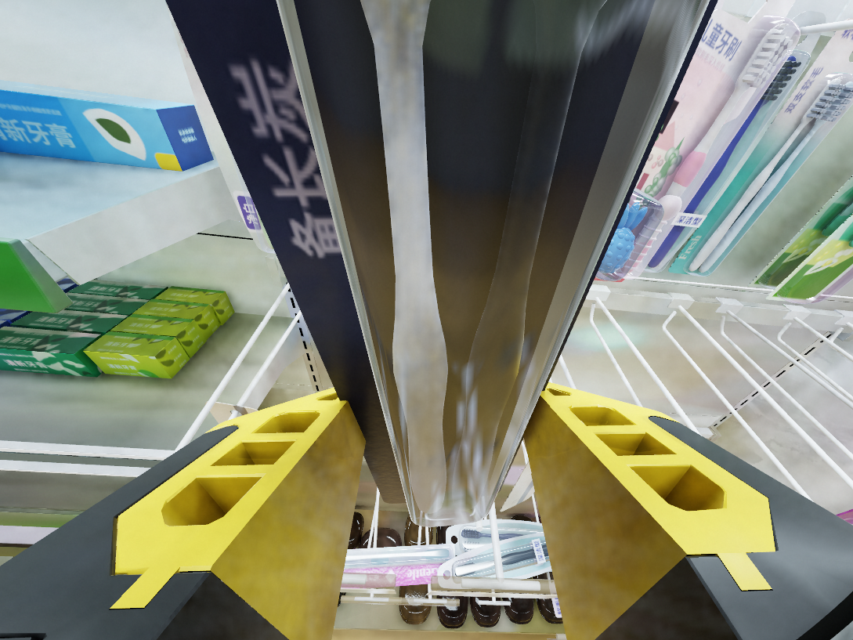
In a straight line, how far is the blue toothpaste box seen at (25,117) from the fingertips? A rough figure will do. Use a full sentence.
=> The separation between the fingertips and the blue toothpaste box seen at (25,117) measures 41 cm.
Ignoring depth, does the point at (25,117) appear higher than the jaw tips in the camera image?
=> Yes.
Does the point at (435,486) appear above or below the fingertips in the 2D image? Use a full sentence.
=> In the 2D image, the point at (435,486) is below the fingertips.
